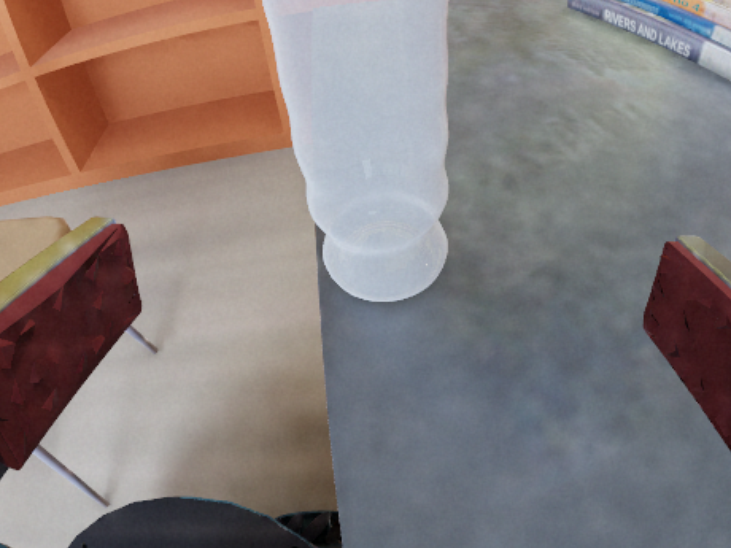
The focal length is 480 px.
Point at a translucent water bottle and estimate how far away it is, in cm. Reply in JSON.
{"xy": [366, 24], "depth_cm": 11.9}
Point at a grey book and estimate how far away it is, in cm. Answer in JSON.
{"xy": [692, 40], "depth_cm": 37.7}
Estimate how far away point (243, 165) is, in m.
1.568
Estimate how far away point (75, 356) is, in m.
0.055
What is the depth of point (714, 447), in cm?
14.2
